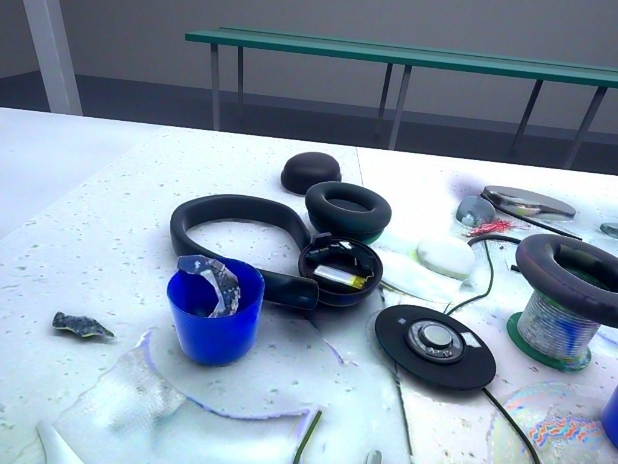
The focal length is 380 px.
how far is it the dark ear cushion ring at pixel (602, 311) to the grey disc at pixel (542, 208) 322 mm
Report the point-to-point distance between the black earcup back plate at pixel (459, 367) and the black headphones at pixel (347, 267). 136 mm
Report the depth value at the black headphones at pixel (347, 267). 369 mm
Camera-to-grey disc at pixel (542, 208) range? 523 mm
Give the range difference of the point at (556, 327) relative to the dark ear cushion ring at pixel (602, 311). 43 mm
What's the depth of the black earcup back plate at pixel (459, 367) in this frame? 269 mm
At what distance from the camera does the point at (157, 287) appear? 329 mm
